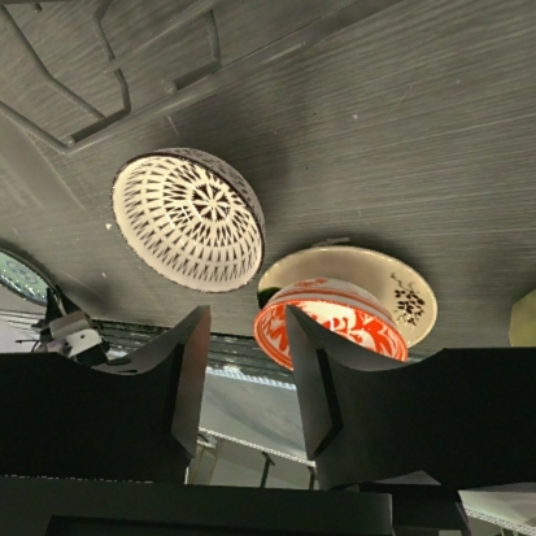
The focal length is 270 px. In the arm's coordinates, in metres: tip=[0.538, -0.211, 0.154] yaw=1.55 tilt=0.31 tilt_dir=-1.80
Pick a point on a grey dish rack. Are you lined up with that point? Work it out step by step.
Grey dish rack: pixel (247, 68)
Going straight down, the gripper lands at: (289, 198)
Offset right in the image ≈ -0.001 m
Offset up in the image ≈ 0.095 m
Image right, in the arm's axes = (cos(yaw), sin(yaw)) = (cos(1.55), sin(1.55)) = (0.021, 1.000)
Image up, in the arm's axes = (-sin(yaw), cos(yaw)) = (-1.000, 0.021)
Move = offset right × image right + offset up × image up = -0.001 × (0.021, 1.000) + 0.095 × (-1.000, 0.021) = (-0.095, 0.001) m
New position = tip + move = (0.538, -0.211) + (-0.095, 0.001) = (0.443, -0.210) m
Distance to move = √((-0.095)² + 0.001²) = 0.095 m
Lined up (within 0.02 m)? 0.095 ≥ 0.02, so no
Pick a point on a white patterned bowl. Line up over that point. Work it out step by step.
White patterned bowl: pixel (205, 236)
Going straight down, the gripper lands at: (289, 198)
Offset right in the image ≈ -0.067 m
Offset up in the image ≈ -0.034 m
Image right, in the arm's axes = (cos(yaw), sin(yaw)) = (cos(1.55), sin(1.55)) = (0.021, 1.000)
Image up, in the arm's axes = (-sin(yaw), cos(yaw)) = (-1.000, 0.021)
Move = offset right × image right + offset up × image up = -0.067 × (0.021, 1.000) + (-0.034) × (-1.000, 0.021) = (0.033, -0.068) m
New position = tip + move = (0.538, -0.211) + (0.033, -0.068) = (0.571, -0.279) m
Distance to move = √(0.033² + (-0.068)²) = 0.076 m
Lined up before moving (within 0.02 m)? 0.076 ≥ 0.02, so no
